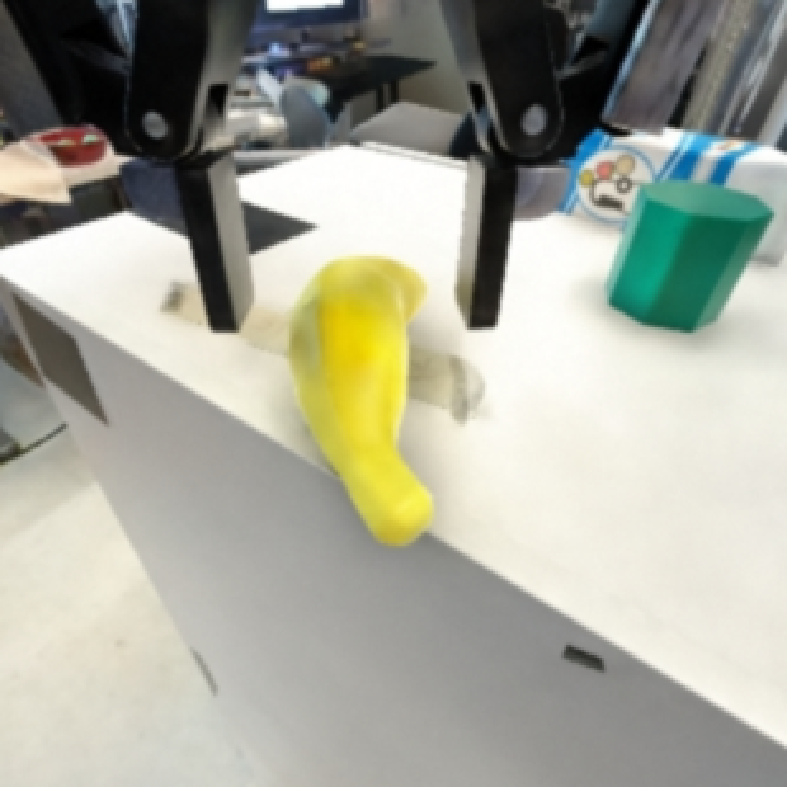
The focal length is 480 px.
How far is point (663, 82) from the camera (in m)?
0.082
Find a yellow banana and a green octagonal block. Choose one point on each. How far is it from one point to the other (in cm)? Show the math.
Yellow banana: pixel (364, 420), depth ≈ 9.6 cm
Green octagonal block: pixel (684, 277), depth ≈ 15.3 cm
Difference in the image plane ≈ 10.8 cm
Depth difference = 15.3 − 9.6 = 5.7 cm
Straight-line distance = √(difference in the image plane² + depth difference²) = √(10.8² + 5.7²) = 12.2 cm
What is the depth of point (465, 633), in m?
0.110
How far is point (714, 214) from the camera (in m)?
0.142
